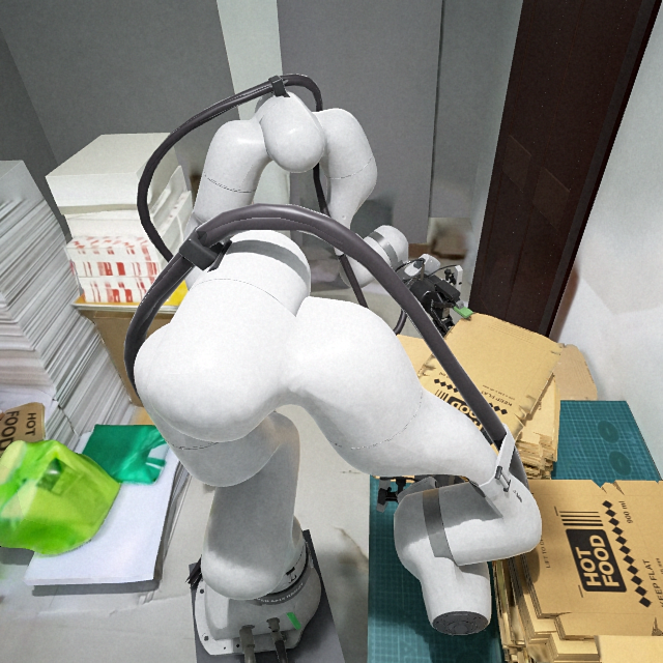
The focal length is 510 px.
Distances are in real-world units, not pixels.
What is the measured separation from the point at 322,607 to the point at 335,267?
7.208 ft

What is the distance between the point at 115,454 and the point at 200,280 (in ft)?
5.160

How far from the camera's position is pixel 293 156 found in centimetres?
92.1

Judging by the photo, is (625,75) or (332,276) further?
(332,276)

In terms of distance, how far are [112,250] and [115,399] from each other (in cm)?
74.2

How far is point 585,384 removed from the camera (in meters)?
1.360

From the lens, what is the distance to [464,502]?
0.624 metres

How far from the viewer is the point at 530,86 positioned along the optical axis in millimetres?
1739

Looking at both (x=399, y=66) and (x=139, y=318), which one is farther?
(x=399, y=66)

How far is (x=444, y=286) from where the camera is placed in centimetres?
117.1

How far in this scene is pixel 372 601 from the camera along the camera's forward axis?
914 mm

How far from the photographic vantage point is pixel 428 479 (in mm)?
744

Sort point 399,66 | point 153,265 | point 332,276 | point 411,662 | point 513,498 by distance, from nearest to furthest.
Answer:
1. point 513,498
2. point 411,662
3. point 153,265
4. point 399,66
5. point 332,276

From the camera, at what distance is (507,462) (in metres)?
0.571

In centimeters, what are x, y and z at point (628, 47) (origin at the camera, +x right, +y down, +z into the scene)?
(71.3, -68.3, 123.0)

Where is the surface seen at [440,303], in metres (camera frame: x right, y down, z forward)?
(0.254, -0.066, 1.190)

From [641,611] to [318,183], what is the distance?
915mm
